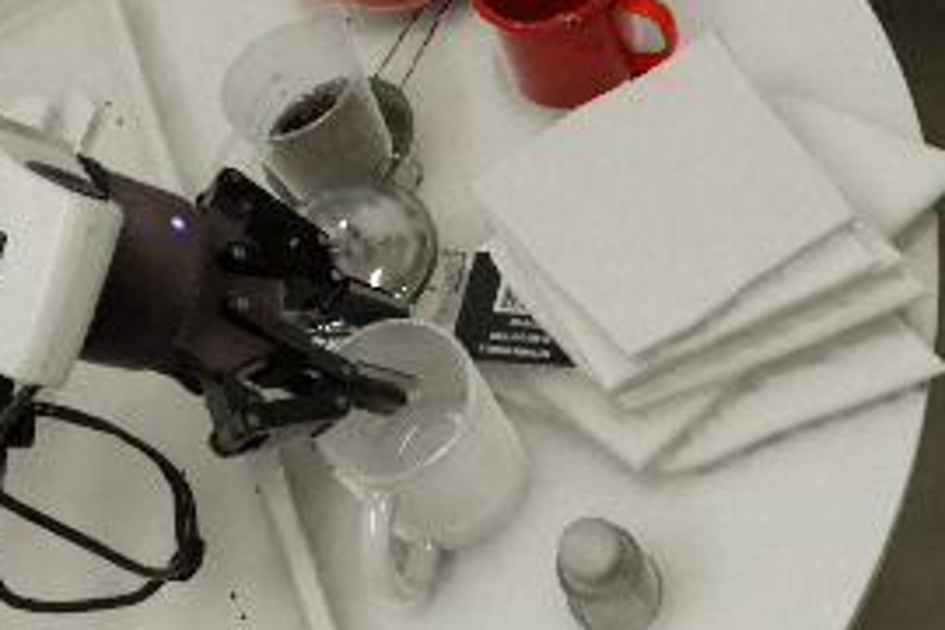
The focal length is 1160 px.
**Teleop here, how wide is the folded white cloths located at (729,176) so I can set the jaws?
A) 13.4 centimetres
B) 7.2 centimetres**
A

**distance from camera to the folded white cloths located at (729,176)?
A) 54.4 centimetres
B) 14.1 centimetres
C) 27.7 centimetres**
A

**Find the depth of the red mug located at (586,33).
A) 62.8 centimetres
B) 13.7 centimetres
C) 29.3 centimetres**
A

